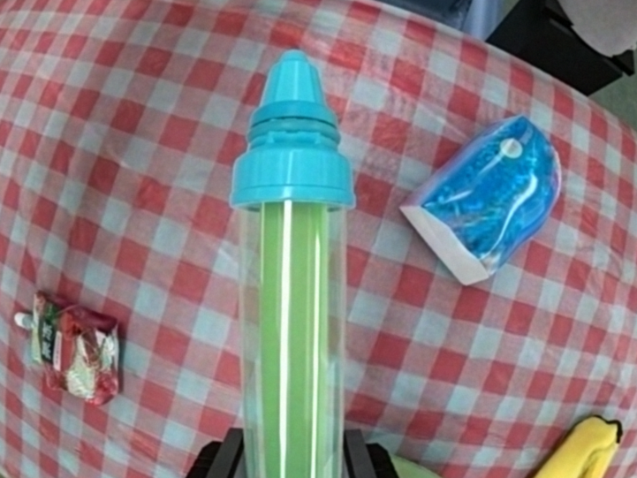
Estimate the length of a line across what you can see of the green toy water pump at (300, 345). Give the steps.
Real size ~ 2.6 cm
Endpoints: (239, 349), (345, 343)
Size in the image = sqrt((345 - 239)**2 + (349 - 343)**2) = 106 px
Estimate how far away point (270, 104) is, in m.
0.081
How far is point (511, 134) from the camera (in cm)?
24.0
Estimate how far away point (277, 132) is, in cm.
8.0
